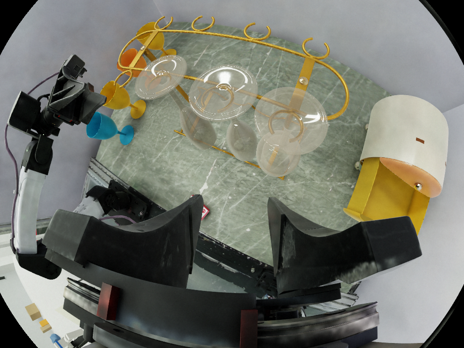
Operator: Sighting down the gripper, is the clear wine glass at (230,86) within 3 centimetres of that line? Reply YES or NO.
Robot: NO
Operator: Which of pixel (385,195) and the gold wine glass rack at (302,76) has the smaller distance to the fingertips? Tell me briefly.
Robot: Should be the gold wine glass rack at (302,76).
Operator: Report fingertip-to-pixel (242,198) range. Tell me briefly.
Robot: approx 36.6 centimetres
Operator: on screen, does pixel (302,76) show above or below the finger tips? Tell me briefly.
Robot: In the frame, pixel (302,76) is above the finger tips.
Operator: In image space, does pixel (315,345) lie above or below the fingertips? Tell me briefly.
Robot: In the image, pixel (315,345) is below the fingertips.
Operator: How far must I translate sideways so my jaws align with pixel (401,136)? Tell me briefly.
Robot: It comes to 32.7 centimetres right.
